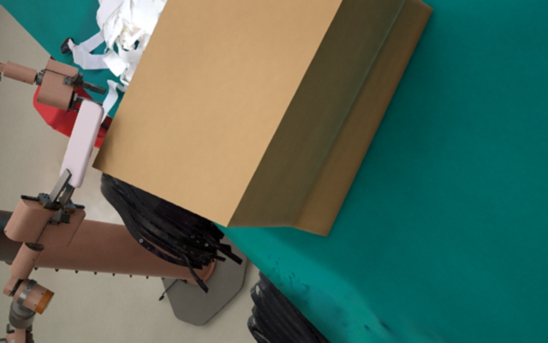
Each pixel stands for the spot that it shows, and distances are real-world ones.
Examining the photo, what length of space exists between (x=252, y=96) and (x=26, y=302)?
0.72m

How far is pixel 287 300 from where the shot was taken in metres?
1.51

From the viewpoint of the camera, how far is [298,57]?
1.03 m

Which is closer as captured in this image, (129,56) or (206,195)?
(206,195)

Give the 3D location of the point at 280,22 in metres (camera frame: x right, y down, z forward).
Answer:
(0.011, -0.245, 1.072)

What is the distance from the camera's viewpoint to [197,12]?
48.33 inches

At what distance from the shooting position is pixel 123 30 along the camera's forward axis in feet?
6.28

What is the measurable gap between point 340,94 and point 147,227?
932 millimetres

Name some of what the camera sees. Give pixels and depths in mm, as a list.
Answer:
- long white strip [78,56]: 2148 mm
- cardboard box [296,108]: 1054 mm
- broad white strip [105,7]: 1933 mm
- black eyelet strap [141,209]: 1912 mm
- phone [74,157]: 1336 mm

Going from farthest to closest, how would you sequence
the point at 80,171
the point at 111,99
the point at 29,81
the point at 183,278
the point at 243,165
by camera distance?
1. the point at 183,278
2. the point at 111,99
3. the point at 29,81
4. the point at 80,171
5. the point at 243,165

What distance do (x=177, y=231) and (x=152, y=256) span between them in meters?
0.50

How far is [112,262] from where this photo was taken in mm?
2246

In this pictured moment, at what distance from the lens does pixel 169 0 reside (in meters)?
1.30

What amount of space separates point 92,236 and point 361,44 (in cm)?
136.6

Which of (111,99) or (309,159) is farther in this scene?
(111,99)

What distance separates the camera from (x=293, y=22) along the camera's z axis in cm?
105.2

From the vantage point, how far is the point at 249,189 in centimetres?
106.5

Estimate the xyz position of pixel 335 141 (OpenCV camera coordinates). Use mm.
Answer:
(121, -58, 1286)
